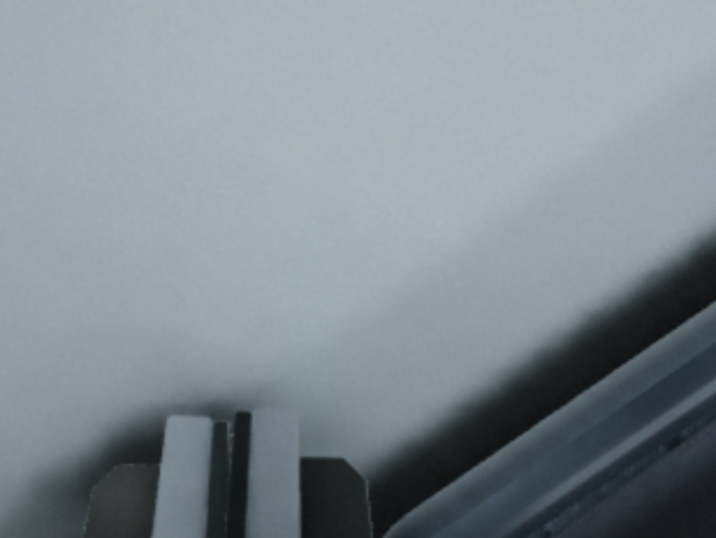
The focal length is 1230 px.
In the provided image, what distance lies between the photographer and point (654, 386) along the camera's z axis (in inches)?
4.82

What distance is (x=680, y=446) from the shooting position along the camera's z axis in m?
0.122

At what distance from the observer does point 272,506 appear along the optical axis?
0.368 ft

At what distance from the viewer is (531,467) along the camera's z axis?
0.123 m

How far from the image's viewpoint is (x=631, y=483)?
12.2cm

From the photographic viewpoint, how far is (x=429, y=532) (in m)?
0.124

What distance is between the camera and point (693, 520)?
0.407 feet

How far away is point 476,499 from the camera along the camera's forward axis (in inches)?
4.87
